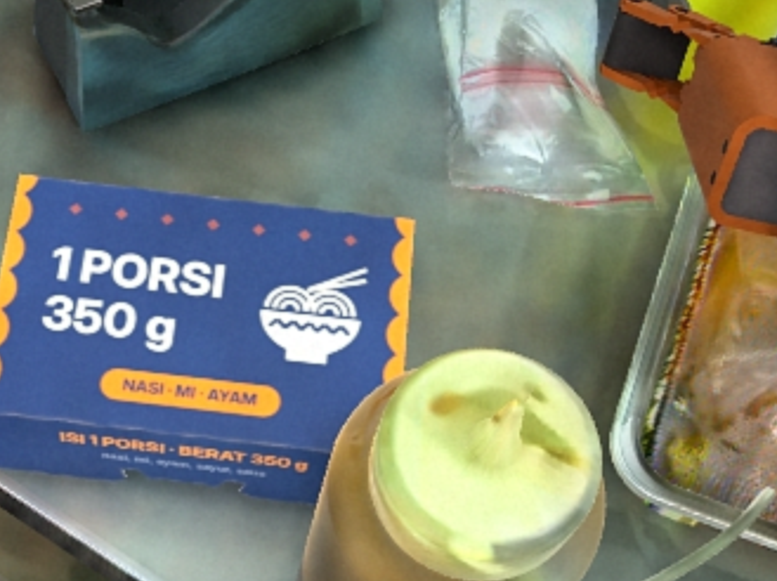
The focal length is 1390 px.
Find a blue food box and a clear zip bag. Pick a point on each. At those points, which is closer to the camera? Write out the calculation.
Blue food box: pixel (140, 289), depth ≈ 58.2 cm
Clear zip bag: pixel (523, 88), depth ≈ 67.4 cm
Depths: 58.2 < 67.4
Closer to the camera: blue food box
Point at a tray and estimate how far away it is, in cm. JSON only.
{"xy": [627, 435], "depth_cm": 57.2}
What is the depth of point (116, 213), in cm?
59.5
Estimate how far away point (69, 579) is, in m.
1.254
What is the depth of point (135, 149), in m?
0.664
